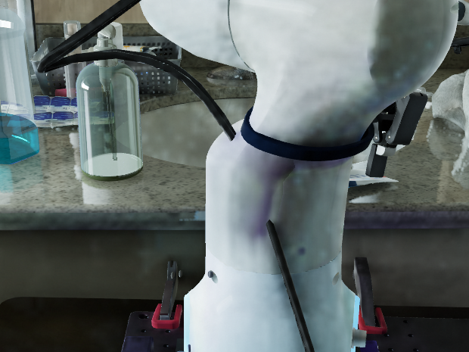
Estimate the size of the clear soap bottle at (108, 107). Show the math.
Actual size ≈ 13.2 cm
Edges: (106, 66), (112, 180)
Apparent size = √((112 - 106)² + (180 - 66)²) = 114 px
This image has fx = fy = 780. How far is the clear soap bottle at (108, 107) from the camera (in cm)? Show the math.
Distance from the camera = focal length × actual size / apparent size = 780 × 13.2 / 114 = 90.3 cm
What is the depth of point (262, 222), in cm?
56.3
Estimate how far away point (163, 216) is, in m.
0.856
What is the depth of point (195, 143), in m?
1.279
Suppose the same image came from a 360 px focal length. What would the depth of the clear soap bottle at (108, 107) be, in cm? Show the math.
Distance from the camera = focal length × actual size / apparent size = 360 × 13.2 / 114 = 41.7 cm
